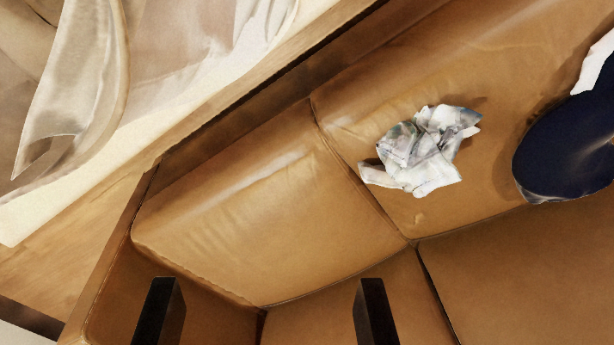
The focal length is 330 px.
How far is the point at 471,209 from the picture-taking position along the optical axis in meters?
0.85

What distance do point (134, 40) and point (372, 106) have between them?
1.551 feet

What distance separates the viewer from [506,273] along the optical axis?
81.9 centimetres

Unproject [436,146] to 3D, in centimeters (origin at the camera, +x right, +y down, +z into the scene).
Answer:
(22.6, -4.8, 60.3)

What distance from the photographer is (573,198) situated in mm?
699

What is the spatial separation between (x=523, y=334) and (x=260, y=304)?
69.2cm

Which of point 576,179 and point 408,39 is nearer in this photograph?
point 408,39

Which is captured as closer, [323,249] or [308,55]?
[323,249]

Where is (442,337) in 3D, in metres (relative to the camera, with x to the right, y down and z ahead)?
(0.316, 0.388, 0.833)

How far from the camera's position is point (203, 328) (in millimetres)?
927

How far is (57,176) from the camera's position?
0.17 meters

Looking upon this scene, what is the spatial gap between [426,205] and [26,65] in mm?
797

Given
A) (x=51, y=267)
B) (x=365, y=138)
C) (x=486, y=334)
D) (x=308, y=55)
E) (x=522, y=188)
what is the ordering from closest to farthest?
(x=365, y=138) < (x=522, y=188) < (x=486, y=334) < (x=308, y=55) < (x=51, y=267)

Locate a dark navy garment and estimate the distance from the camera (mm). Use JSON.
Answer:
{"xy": [549, 150], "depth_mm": 643}

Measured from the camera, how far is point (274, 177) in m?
0.70

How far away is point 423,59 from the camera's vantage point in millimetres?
591

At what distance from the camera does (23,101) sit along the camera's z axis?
1.034ft

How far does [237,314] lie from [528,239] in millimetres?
837
